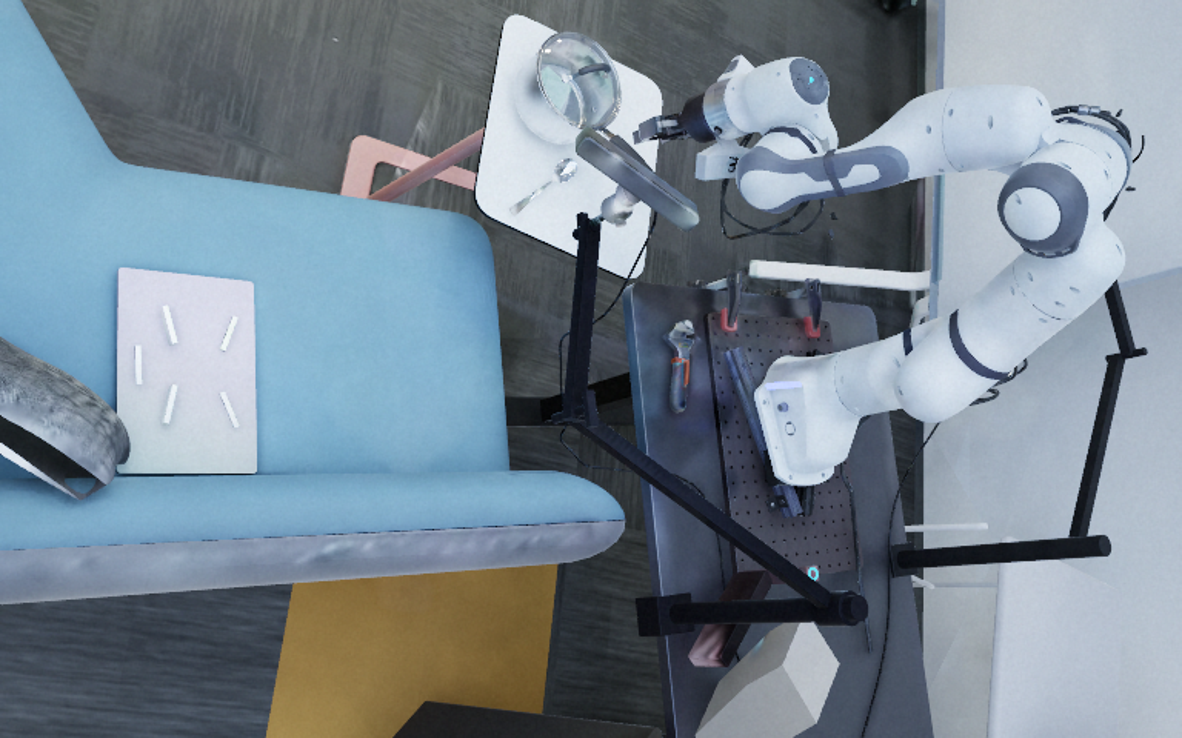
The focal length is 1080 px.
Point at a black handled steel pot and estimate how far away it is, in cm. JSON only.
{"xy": [539, 111], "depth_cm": 182.2}
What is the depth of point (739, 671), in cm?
164.5
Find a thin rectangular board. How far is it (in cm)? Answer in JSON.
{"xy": [207, 362], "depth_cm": 163.5}
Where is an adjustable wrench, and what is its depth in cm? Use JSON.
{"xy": [682, 351], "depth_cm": 178.3}
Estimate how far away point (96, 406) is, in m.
1.304
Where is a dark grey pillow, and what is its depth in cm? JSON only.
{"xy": [46, 406], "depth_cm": 122.6}
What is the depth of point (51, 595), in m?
1.216
